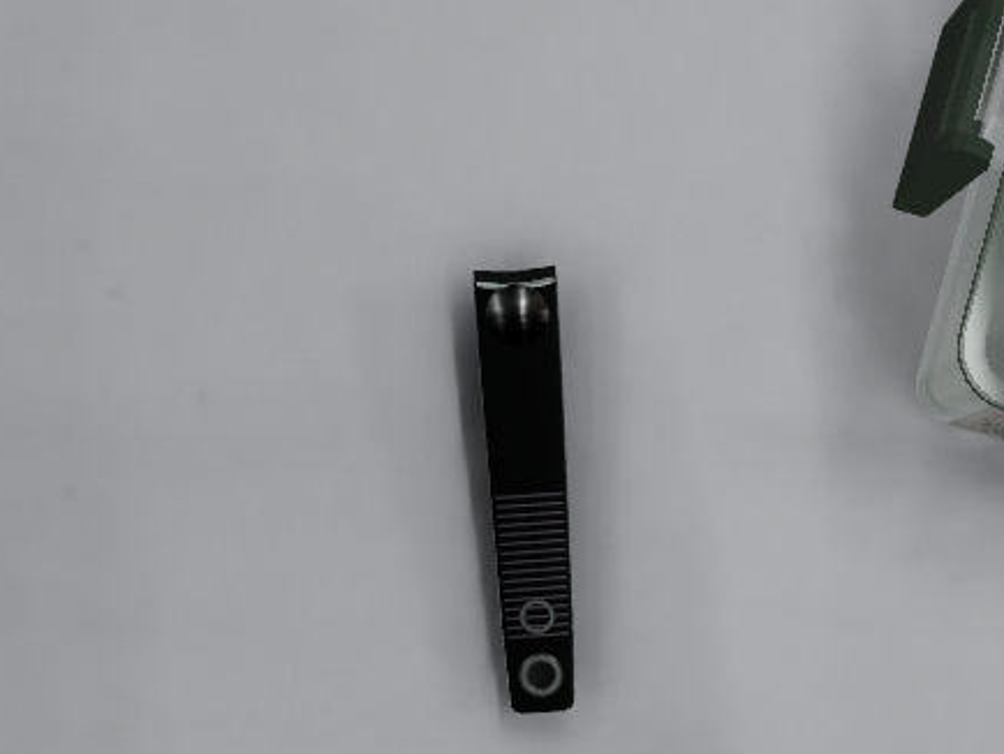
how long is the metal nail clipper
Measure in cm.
5.6 cm
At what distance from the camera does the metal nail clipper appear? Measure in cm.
18.4 cm
